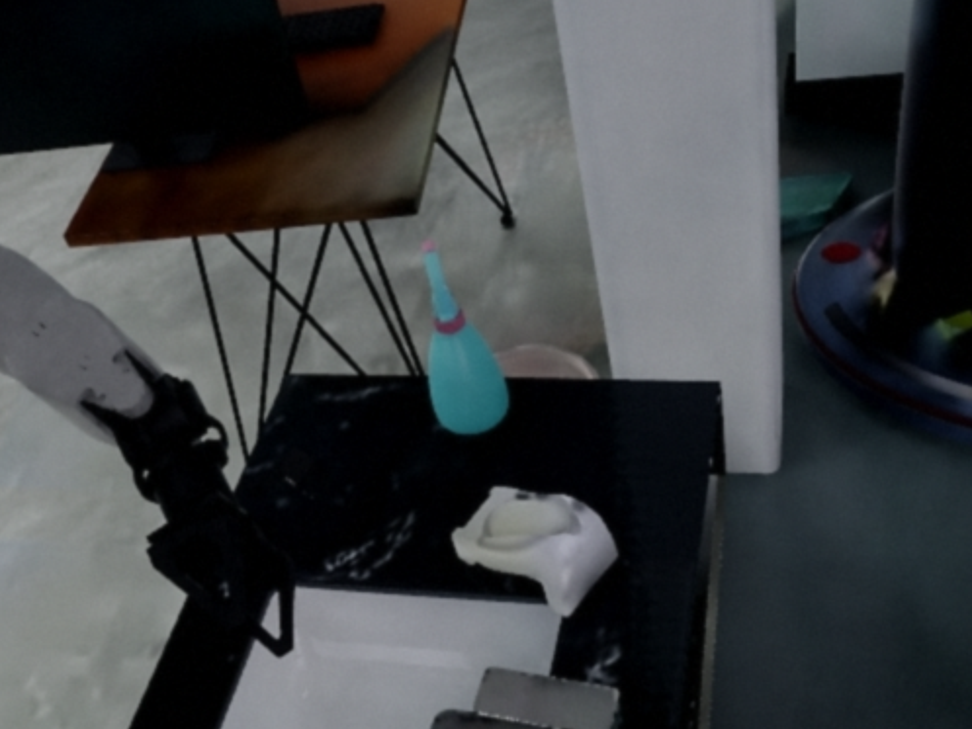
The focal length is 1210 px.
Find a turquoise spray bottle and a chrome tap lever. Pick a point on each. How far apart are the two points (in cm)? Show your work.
Turquoise spray bottle: pixel (470, 384), depth ~ 125.1 cm
Chrome tap lever: pixel (583, 712), depth ~ 84.9 cm
Difference across the image ~ 26.2 cm
Depth difference = 125.1 - 84.9 = 40.2 cm
Straight-line distance = sqrt(difference across the image**2 + depth difference**2) = sqrt(26.2**2 + 40.2**2) = 48.0 cm
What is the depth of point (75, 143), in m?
2.05
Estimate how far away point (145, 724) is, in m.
1.13
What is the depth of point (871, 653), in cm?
162.4
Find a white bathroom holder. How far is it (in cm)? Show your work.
Pixel: (538, 557)
Opposite edges: (480, 508), (600, 574)
Apparent span = sqrt((600 - 480)**2 + (574 - 508)**2) = 137 px
Actual span ~ 13.4 cm
Distance from the camera = focal length * actual span / apparent span = 1210 * 13.4 / 137 = 118.4 cm
